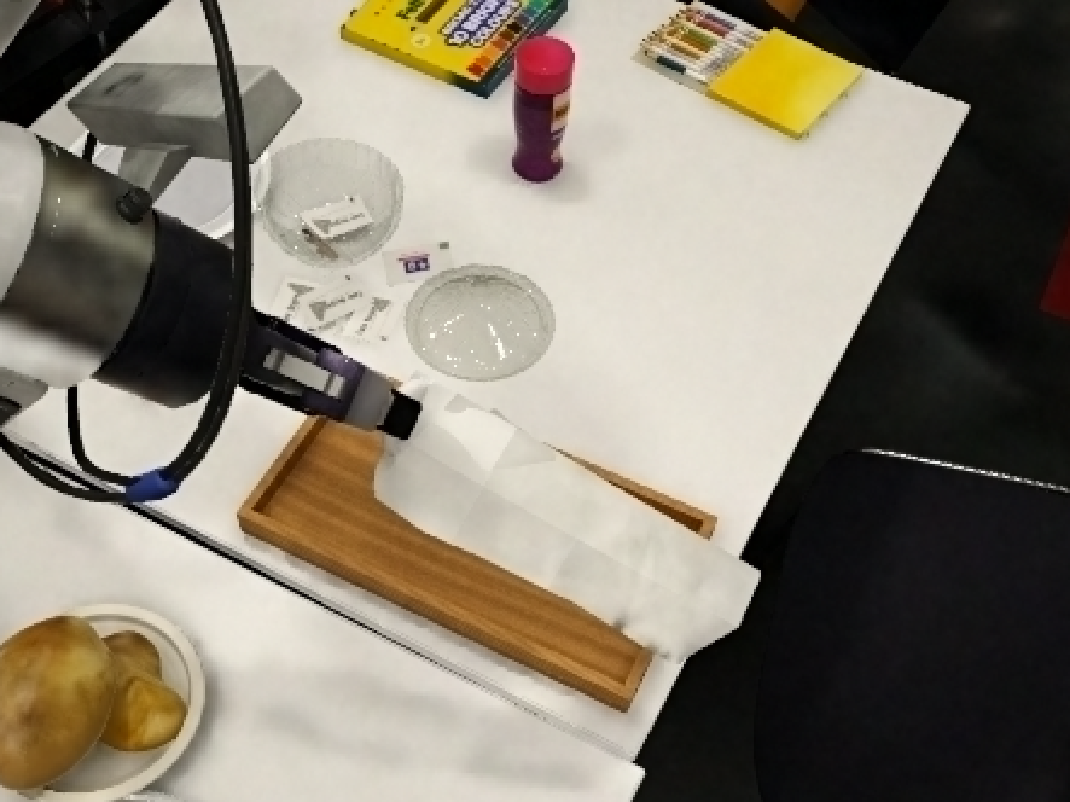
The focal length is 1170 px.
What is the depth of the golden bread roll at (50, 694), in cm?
73.4
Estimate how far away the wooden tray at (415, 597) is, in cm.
82.4
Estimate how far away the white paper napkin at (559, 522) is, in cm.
67.4
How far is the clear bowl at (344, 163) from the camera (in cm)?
99.5
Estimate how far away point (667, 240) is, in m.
1.023
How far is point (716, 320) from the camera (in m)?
0.977
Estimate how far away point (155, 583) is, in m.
0.836
